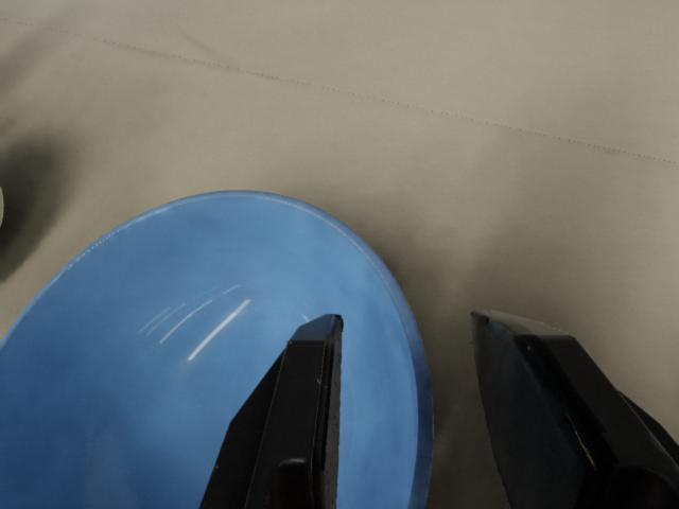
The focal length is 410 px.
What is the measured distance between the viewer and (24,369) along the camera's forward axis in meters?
0.132

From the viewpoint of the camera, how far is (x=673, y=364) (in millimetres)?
130

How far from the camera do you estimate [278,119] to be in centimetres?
23.2

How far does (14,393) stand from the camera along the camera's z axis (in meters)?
0.129

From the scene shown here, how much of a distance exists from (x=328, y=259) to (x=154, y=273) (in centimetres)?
6.8

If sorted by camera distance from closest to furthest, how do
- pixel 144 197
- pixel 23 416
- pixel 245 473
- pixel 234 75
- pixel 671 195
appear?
pixel 245 473 < pixel 23 416 < pixel 671 195 < pixel 144 197 < pixel 234 75

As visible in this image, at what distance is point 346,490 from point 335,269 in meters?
0.069

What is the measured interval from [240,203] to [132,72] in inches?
8.99

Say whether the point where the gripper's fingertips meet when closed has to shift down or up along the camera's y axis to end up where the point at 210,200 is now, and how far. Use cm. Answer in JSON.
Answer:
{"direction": "up", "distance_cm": 3.7}

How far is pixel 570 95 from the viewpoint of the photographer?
0.620ft

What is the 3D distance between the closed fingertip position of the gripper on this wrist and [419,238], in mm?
78

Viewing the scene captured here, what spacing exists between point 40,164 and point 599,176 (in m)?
0.318

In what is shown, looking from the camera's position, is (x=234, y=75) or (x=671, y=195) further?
(x=234, y=75)

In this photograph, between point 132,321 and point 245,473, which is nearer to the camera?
point 245,473

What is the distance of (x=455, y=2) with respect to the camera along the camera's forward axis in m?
0.241

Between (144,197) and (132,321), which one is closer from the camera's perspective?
(132,321)

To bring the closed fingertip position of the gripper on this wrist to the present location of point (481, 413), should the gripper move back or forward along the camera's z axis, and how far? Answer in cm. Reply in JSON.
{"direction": "forward", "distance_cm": 3.5}

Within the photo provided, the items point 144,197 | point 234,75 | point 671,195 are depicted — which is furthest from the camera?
point 234,75

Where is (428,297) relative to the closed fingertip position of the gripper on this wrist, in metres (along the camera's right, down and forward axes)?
(0.020, -0.002, 0.058)

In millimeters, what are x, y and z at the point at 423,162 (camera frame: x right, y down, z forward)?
(39, -43, 192)

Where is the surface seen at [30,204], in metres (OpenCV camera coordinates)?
(-0.189, -0.031, 0.252)

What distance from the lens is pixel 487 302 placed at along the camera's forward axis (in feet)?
0.505

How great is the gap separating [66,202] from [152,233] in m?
0.142

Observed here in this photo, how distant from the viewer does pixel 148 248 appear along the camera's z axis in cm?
14.6

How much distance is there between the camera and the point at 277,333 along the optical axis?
0.530 feet

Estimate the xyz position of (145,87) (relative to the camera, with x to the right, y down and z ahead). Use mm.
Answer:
(-132, -114, 281)

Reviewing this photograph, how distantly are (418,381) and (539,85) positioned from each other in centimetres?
17.0
